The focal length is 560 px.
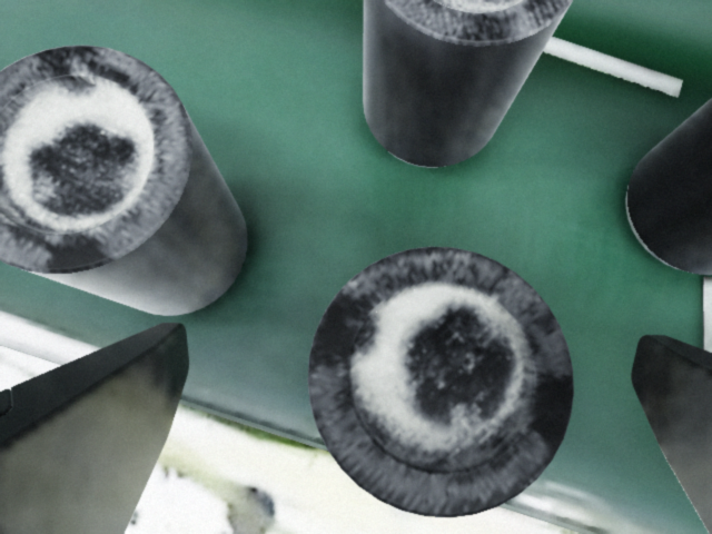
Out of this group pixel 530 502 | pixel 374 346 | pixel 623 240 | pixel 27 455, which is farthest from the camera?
pixel 623 240

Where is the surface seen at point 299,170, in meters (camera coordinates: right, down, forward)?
(-0.024, -0.041, 0.240)

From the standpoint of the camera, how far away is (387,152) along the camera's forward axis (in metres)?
0.242

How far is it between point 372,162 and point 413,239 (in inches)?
1.51

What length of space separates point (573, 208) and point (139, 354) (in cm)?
19.9

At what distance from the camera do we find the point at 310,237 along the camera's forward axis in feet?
0.765

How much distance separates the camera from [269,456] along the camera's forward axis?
0.665ft

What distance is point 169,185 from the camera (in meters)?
0.138

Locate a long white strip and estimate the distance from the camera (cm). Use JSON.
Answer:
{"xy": [664, 85], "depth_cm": 24.7}

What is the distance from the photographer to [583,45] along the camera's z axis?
0.254 m

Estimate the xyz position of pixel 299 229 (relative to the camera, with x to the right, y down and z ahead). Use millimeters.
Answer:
(-24, -16, 234)

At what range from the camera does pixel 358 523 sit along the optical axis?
7.80 inches

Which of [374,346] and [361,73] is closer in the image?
[374,346]

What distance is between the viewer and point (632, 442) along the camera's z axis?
216 mm

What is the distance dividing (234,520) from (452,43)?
172 millimetres

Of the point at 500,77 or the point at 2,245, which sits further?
the point at 500,77

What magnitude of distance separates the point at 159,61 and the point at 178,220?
0.462 feet

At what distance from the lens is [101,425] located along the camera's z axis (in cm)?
7.7
